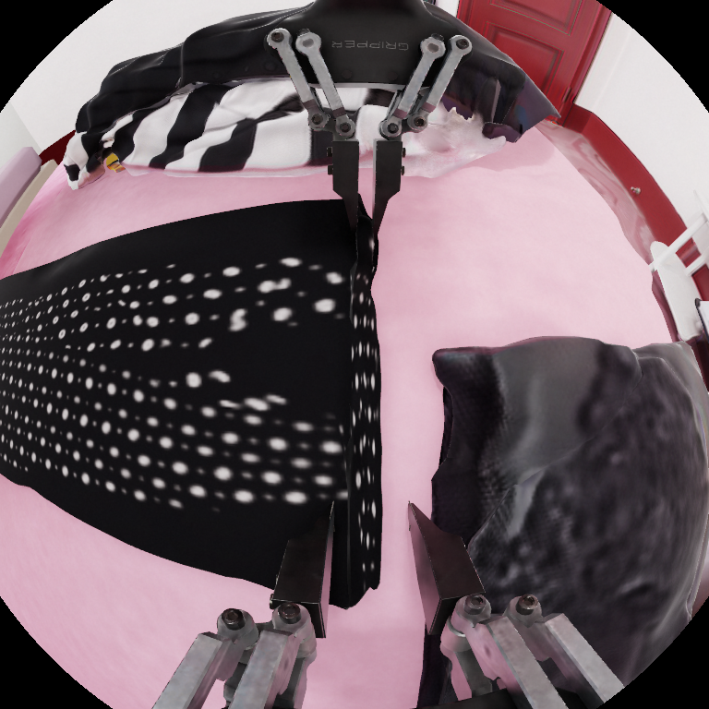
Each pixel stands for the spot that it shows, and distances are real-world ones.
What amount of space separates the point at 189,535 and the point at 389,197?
0.640ft

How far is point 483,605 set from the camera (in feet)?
0.152

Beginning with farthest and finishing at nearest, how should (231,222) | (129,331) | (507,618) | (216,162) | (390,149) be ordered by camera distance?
(216,162)
(231,222)
(129,331)
(390,149)
(507,618)

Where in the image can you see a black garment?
[234, 60]

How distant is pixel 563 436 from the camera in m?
0.099

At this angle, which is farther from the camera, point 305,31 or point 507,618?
point 305,31

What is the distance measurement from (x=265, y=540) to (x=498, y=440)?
114 millimetres

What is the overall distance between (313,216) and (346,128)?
0.070 m

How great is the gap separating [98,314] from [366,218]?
0.190 m

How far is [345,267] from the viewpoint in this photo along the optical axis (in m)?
0.155

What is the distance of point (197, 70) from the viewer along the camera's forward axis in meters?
0.155

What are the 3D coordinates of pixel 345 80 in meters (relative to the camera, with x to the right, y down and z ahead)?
(-0.004, -0.119, 0.090)

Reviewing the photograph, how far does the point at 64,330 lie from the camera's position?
0.145 m

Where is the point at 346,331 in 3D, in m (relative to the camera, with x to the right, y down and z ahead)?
(-0.004, -0.011, 0.143)

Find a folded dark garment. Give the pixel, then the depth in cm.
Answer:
(560,412), 10.2 cm

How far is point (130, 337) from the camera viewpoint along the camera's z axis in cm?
14.3

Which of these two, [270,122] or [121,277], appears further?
[270,122]

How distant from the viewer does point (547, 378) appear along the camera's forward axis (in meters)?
0.108

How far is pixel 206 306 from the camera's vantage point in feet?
0.490
